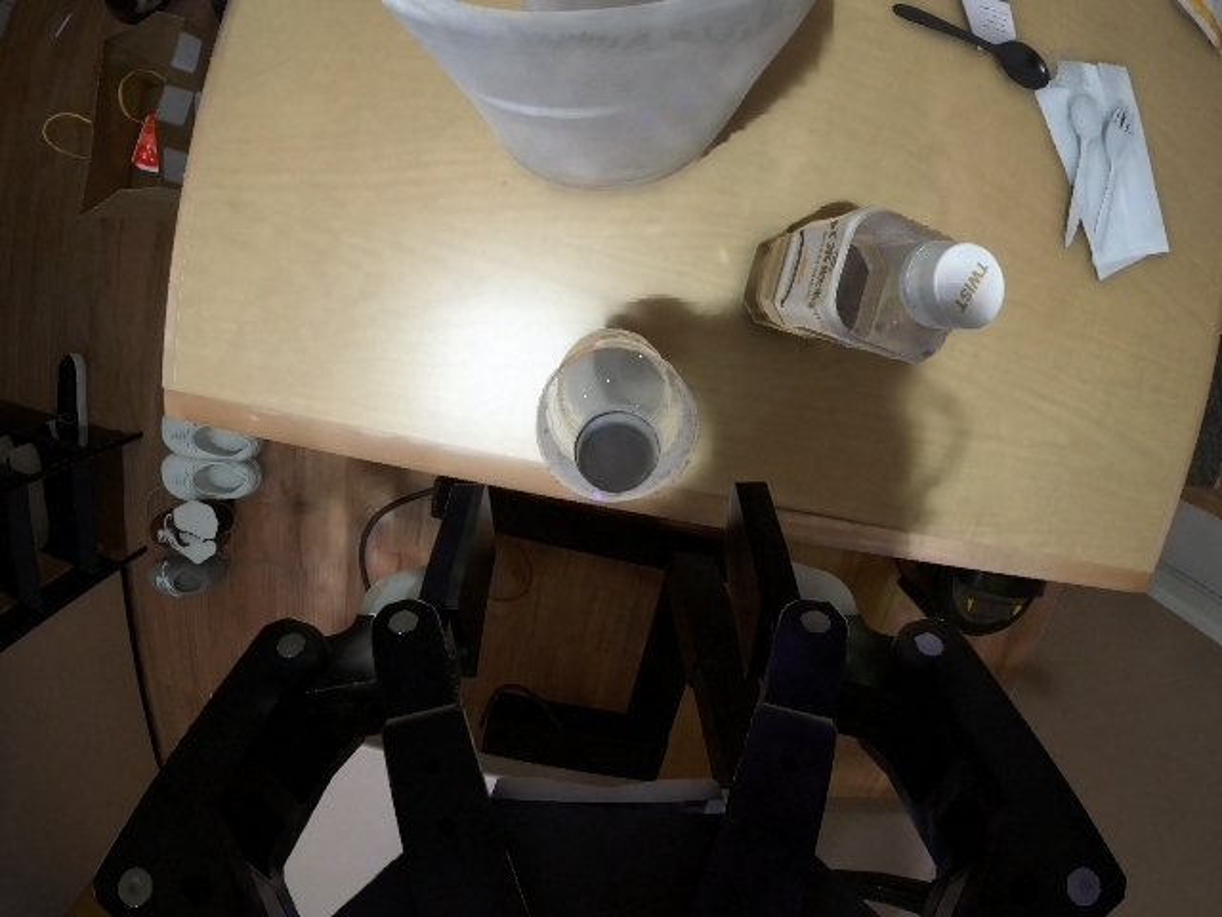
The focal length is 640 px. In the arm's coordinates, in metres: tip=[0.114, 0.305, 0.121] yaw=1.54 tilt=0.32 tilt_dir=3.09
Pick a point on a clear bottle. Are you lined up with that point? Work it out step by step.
Clear bottle: at (808, 266)
Going straight down, the gripper lands at: (609, 441)
Error right in the image ≈ 0.093 m
Error up in the image ≈ 0.064 m
Image right, in the arm's axes = (cos(yaw), sin(yaw)) = (cos(1.54), sin(1.54)) = (0.031, 1.000)
Image up, in the arm's axes = (-sin(yaw), cos(yaw)) = (-1.000, 0.031)
Move = error right * image right + error up * image up = 0.093 * (0.031, 1.000) + 0.064 * (-1.000, 0.031) = (-0.061, 0.095) m
Goal = tip + move = (0.114, 0.305) + (-0.061, 0.095) = (0.053, 0.400) m
Distance to move = sqrt((-0.061)^2 + 0.095^2) = 0.113 m
Lined up (within 0.02 m)? 0.113 >= 0.02, so no
